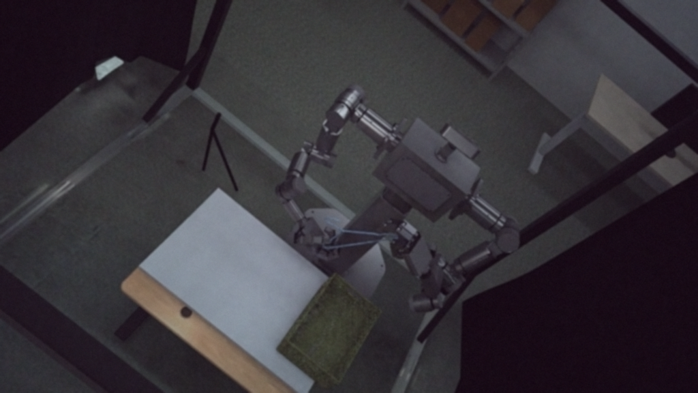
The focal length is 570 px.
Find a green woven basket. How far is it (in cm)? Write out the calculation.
Position in the image: (346, 357)
Opposite edges: (302, 371), (360, 293)
Apparent size = √((360 − 302)² + (371 − 293)²) = 97 px
Physical size ≈ 39.9 cm
Depth = focal length × physical size ÷ apparent size = 570 × 39.9 ÷ 97 = 234.5 cm
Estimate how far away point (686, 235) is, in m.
2.30
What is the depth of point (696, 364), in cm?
184.6
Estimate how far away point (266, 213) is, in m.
3.29
